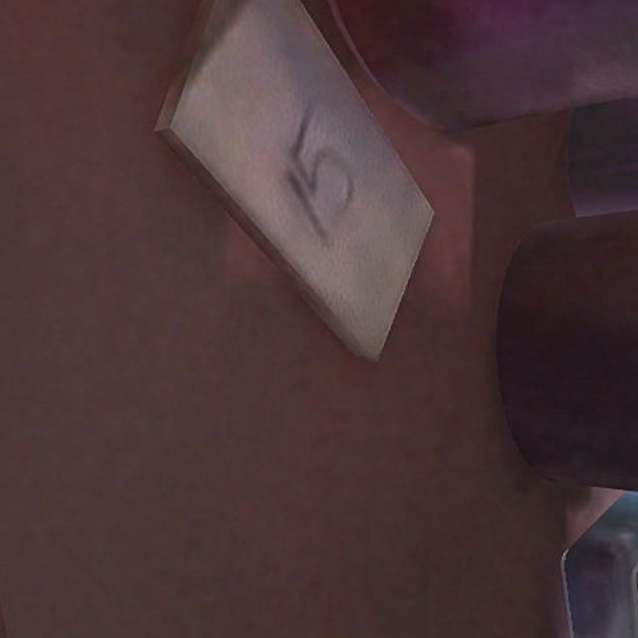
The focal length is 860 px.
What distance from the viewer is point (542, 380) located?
12.67 inches

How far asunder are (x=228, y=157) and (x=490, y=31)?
82 mm

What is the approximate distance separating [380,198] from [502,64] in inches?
2.11

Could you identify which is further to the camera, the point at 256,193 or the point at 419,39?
the point at 419,39

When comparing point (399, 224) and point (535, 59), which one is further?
point (399, 224)

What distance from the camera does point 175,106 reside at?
0.205 metres

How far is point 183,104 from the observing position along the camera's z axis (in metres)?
0.206

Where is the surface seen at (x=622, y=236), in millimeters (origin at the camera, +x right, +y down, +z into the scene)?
(113, -31, 321)

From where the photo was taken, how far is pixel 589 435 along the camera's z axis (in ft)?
1.045

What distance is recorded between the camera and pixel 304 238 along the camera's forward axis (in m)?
0.239

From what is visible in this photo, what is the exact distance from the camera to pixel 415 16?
242 mm

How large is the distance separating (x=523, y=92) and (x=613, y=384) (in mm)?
110

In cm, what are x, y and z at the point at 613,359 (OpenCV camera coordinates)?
(10.3, 1.4, 30.3)

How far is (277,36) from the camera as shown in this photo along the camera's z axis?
23.3 cm

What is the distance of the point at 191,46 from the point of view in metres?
0.213

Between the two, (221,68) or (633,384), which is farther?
(633,384)

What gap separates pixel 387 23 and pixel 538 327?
0.132 m

